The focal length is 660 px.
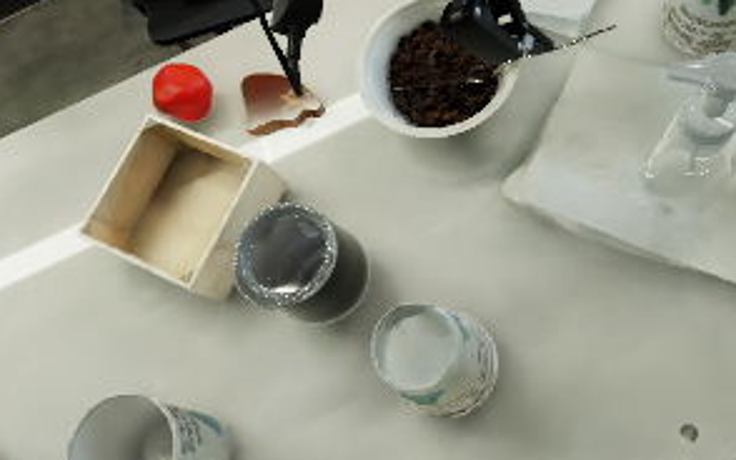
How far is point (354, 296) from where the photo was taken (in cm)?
57.0

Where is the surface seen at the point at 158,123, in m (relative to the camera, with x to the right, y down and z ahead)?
(-0.197, -0.104, 0.676)

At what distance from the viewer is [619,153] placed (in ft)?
1.898

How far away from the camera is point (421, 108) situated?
24.38 inches

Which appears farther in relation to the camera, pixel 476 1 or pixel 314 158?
pixel 314 158

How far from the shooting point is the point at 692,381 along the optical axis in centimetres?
51.9

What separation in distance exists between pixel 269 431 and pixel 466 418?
0.585 ft

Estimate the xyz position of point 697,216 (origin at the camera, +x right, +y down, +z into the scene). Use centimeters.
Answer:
(28.9, -1.2, 54.7)

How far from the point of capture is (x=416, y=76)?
647 mm

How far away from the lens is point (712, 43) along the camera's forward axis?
1.883ft

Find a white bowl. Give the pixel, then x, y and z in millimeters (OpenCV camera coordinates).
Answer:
(424,3), at (57, -219, 636)

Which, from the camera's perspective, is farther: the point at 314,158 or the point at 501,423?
the point at 314,158

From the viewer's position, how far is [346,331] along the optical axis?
2.028 ft

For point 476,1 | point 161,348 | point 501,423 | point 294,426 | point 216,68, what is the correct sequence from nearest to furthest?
point 476,1 → point 501,423 → point 294,426 → point 161,348 → point 216,68

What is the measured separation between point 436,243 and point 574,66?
0.213 m

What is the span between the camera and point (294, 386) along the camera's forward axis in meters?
0.618

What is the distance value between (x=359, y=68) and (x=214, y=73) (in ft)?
0.642

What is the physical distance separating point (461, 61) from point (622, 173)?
7.56 inches

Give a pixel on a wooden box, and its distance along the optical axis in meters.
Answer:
(171, 201), 0.706 meters
